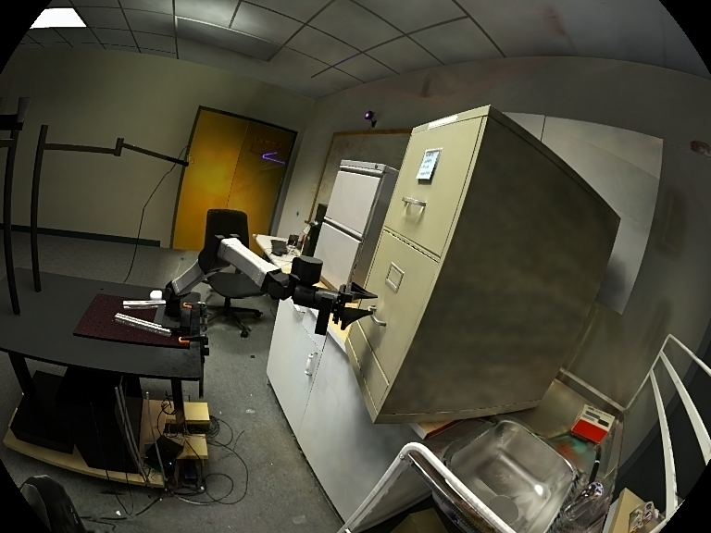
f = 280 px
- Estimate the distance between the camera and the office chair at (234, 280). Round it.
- Roughly 2.21 m from the viewpoint.
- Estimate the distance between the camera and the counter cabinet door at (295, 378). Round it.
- Roughly 1.36 m from the viewpoint.
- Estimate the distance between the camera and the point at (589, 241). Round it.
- Roughly 0.62 m from the viewpoint.
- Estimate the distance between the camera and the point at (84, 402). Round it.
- Roughly 0.55 m from the viewpoint.
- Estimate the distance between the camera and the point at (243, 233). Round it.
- Roughly 2.29 m from the viewpoint.
